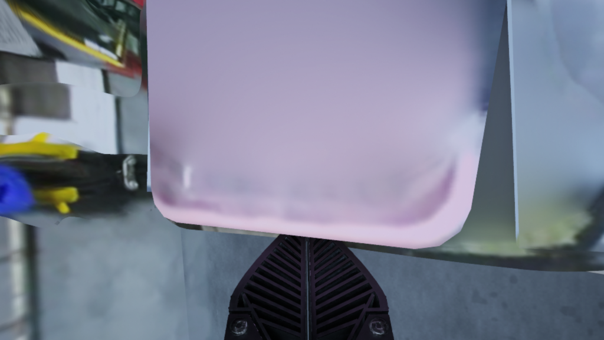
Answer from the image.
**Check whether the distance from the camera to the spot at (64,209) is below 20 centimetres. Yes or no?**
No

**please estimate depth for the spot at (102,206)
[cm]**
35.6 centimetres

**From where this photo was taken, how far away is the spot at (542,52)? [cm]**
15.5 centimetres

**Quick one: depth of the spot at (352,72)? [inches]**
3.6 inches

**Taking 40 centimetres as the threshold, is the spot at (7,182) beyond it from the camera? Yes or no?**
No

